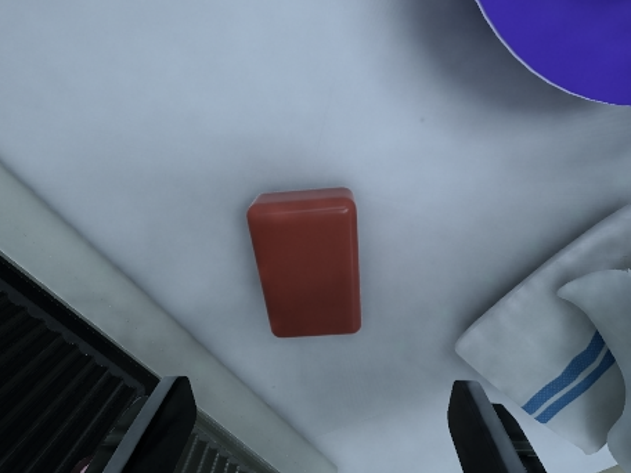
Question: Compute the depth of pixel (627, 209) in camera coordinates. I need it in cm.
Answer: Maybe 18.2 centimetres.

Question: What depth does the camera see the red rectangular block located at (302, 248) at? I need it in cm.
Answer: It's 18.1 centimetres away.

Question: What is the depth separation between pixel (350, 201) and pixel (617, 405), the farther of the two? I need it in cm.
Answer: The gap is 5.1 centimetres.

